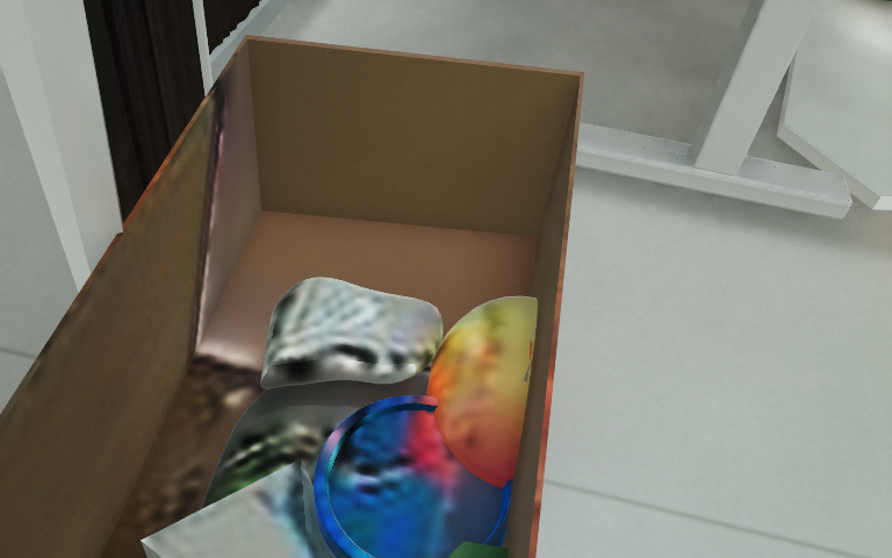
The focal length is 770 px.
I'd like to know the width of the multicoloured ball located at <504, 334>. (Unit: cm) 5.0cm
What's the depth of the multicoloured ball located at <504, 334> in this frame in cm? 37.8cm
